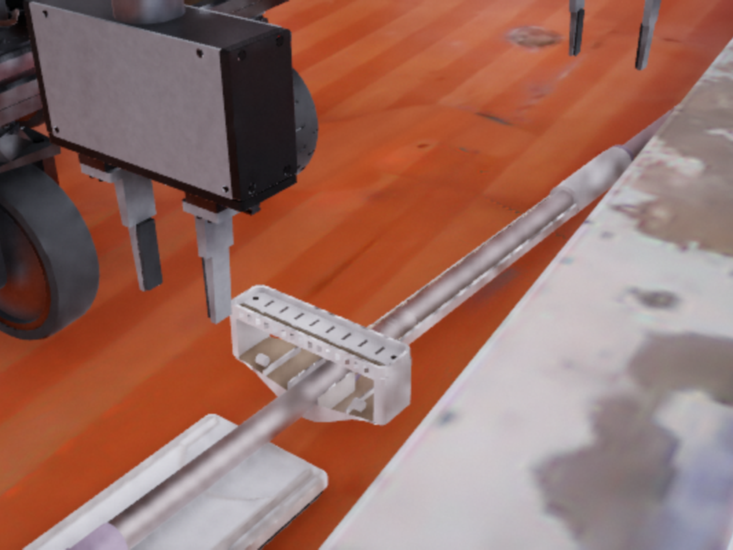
camera range to the long metal rod at (176,492): 644 mm
camera-to-point (21,332) distance: 828 mm
range the long metal rod at (176,492) to point (300,319): 163 mm
sensor-to-point (242,314) distance: 748 mm
point (300,319) depth value: 744 mm
point (366,354) camera distance: 706 mm
measured depth of point (327,407): 748 mm
